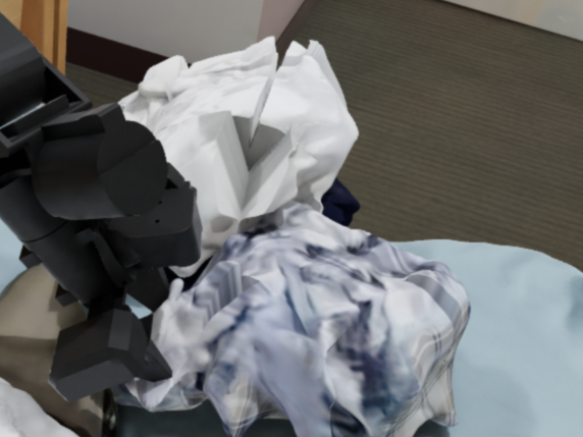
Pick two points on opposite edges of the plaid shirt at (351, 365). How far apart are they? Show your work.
True size ≈ 25.3 cm
Edges: (172, 281), (455, 414)
Apparent size = √((455 − 172)² + (414 − 281)²) = 313 px
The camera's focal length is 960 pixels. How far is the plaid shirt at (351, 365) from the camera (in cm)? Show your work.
Distance from the camera = focal length × true size / apparent size = 960 × 25.3 / 313 = 77.6 cm
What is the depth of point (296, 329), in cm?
70.9
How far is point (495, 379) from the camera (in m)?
0.851
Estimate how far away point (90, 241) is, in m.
0.638
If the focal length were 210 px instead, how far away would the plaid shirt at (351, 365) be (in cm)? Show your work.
Distance from the camera = focal length × true size / apparent size = 210 × 25.3 / 313 = 17.0 cm
